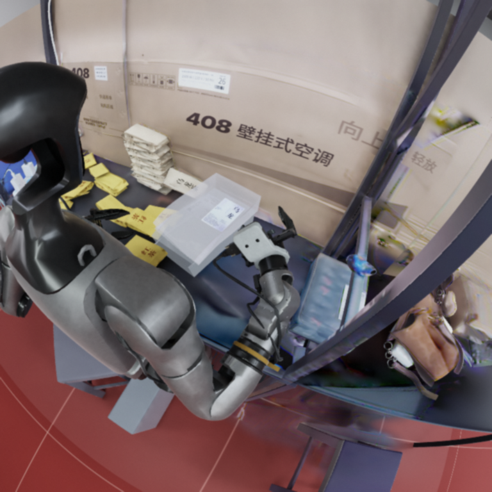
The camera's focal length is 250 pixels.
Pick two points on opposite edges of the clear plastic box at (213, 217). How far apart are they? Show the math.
Physical size: about 15.3 cm
Endpoints: (188, 191), (229, 235)
Size in the image = sqrt((229 - 188)^2 + (235 - 191)^2) = 60 px
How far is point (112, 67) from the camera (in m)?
0.540
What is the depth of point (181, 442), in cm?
89.9
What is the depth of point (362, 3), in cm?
26.2
